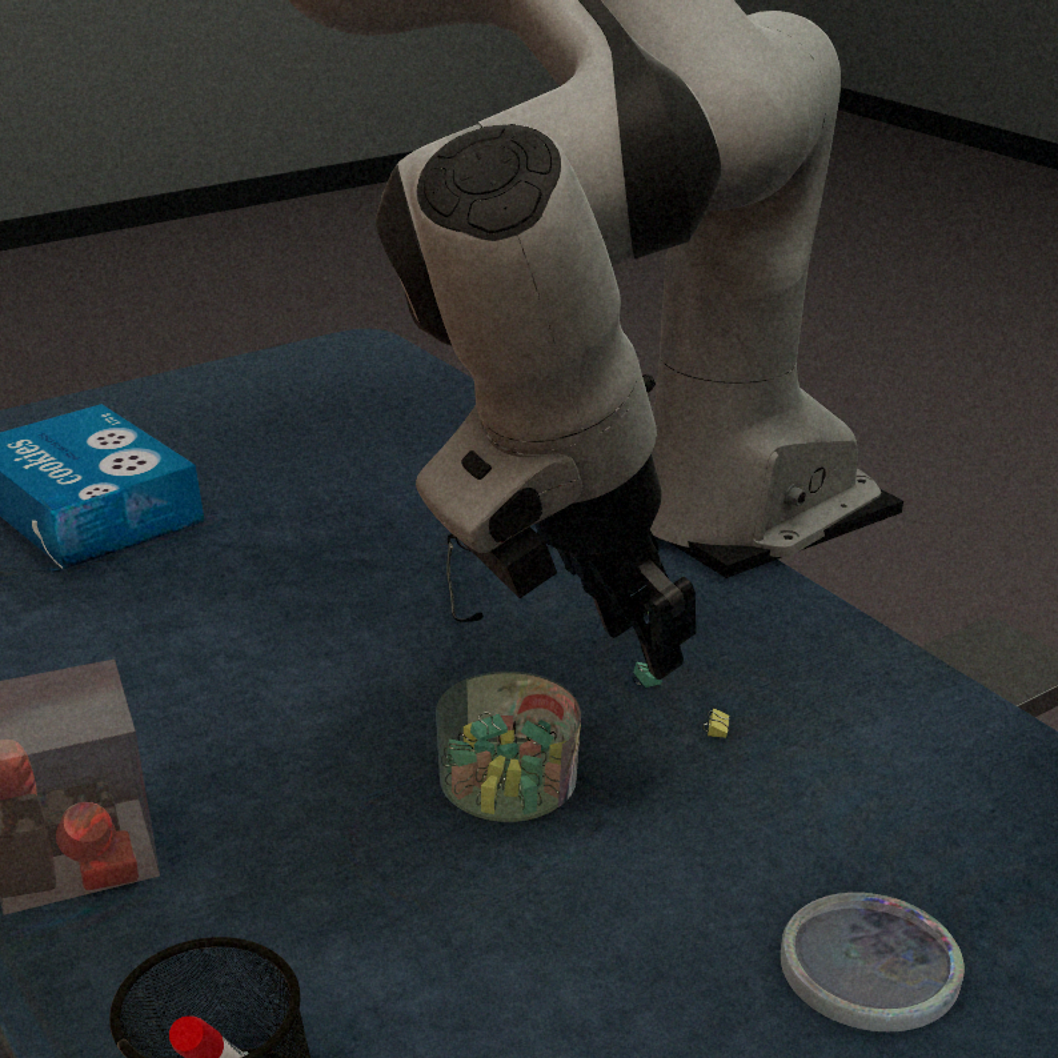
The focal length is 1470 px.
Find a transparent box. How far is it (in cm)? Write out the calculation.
Position in the image: (69, 784)
Opposite edges: (34, 674), (77, 896)
Size in the image = √((77 - 34)² + (896 - 674)²) = 226 px
Physical size ≈ 13.3 cm
Depth = focal length × physical size / size in the image = 1470 × 13.3 / 226 = 86.5 cm
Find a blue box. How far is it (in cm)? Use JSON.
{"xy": [128, 476], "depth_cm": 121.4}
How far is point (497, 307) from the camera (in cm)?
68.6
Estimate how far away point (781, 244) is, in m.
1.114
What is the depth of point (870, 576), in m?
2.693
